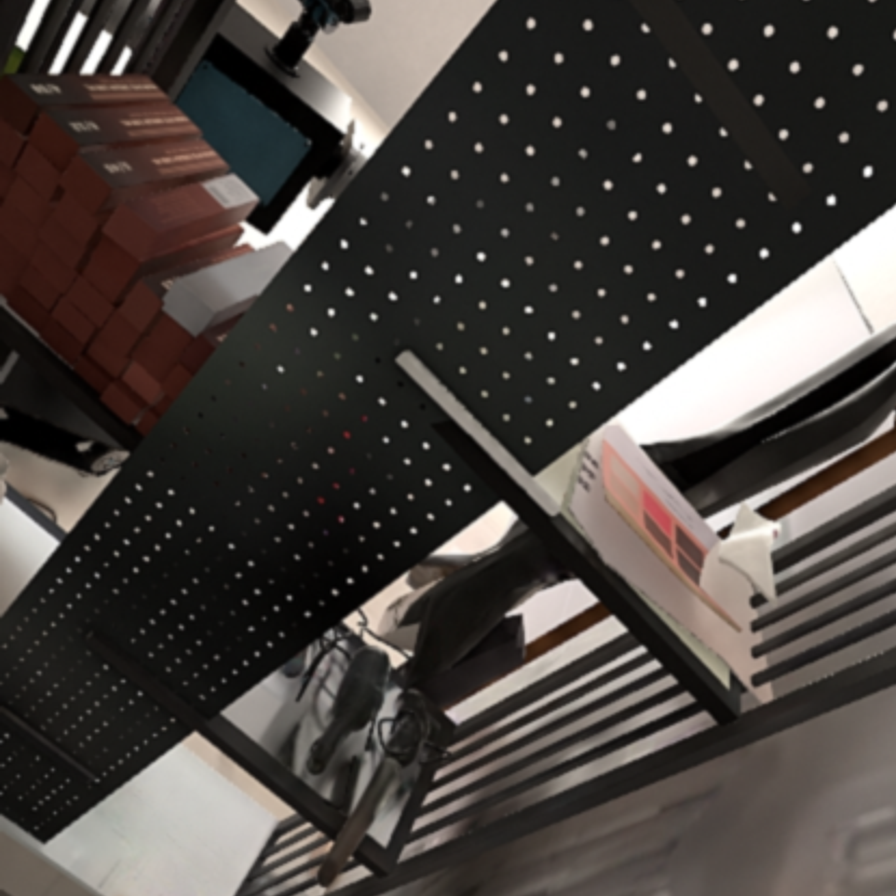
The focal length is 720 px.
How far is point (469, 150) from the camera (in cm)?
56.5
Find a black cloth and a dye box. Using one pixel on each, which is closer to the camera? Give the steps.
Black cloth: pixel (458, 609), depth ≈ 124.6 cm
Dye box: pixel (89, 128), depth ≈ 69.3 cm
Comparison: 69.3 < 124.6
Closer: dye box
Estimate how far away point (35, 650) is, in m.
1.01
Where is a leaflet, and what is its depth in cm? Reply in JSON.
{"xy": [679, 534], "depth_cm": 89.0}
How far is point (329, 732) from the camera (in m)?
1.07
